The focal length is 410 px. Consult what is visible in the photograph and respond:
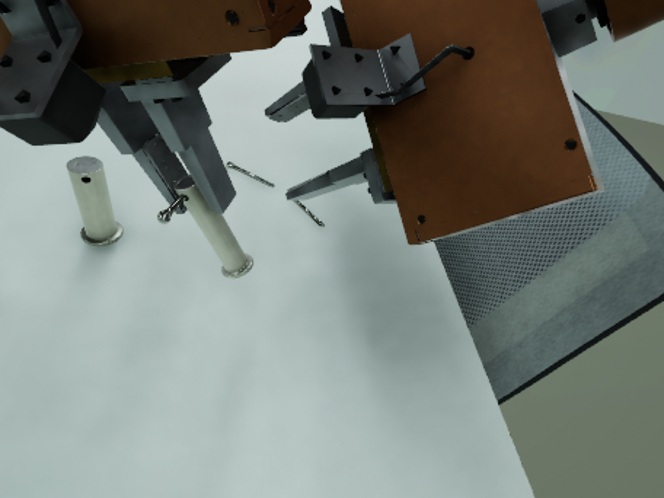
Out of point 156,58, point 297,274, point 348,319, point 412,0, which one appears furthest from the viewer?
point 297,274

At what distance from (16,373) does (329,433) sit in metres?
0.179

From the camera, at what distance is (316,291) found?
333 mm

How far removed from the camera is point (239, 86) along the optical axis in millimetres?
537

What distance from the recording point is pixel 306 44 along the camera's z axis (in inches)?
26.92

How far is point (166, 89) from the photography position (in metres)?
0.158

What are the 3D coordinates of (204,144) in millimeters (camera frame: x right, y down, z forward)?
(-57, -49, 198)

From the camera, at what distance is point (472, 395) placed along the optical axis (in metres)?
0.291

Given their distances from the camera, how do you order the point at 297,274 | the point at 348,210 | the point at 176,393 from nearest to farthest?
the point at 176,393 < the point at 297,274 < the point at 348,210

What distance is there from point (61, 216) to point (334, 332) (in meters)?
0.226

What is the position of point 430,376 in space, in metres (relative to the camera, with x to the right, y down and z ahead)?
(0.075, 0.093, 0.297)

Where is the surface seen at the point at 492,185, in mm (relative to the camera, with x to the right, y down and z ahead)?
(67, -26, 158)

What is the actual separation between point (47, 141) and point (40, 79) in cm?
2.2

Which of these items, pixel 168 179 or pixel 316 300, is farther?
pixel 316 300

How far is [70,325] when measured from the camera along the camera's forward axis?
28.5 cm

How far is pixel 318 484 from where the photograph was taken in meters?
0.241

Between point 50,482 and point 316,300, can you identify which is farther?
point 316,300

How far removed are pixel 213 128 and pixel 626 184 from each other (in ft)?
1.340

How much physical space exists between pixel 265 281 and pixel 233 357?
0.066 metres

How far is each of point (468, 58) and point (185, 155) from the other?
13.4 cm

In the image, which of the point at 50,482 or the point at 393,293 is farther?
the point at 393,293

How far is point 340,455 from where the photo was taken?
0.253 meters

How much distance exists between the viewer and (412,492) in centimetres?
24.4
